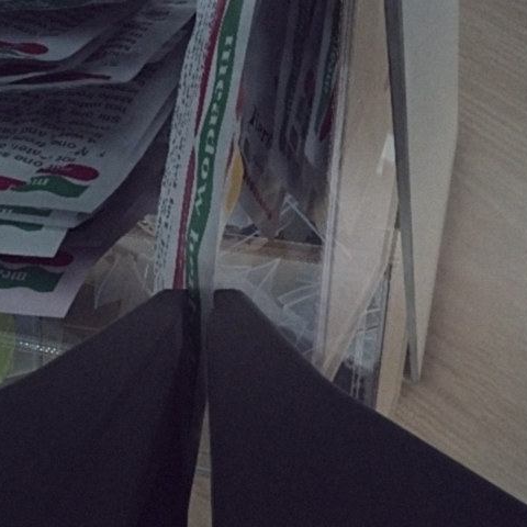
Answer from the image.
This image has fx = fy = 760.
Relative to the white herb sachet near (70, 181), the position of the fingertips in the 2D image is lower.
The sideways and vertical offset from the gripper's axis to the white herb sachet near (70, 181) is 1.3 inches left and 0.7 inches down.
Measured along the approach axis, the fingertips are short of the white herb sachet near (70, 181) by 3.5 inches.
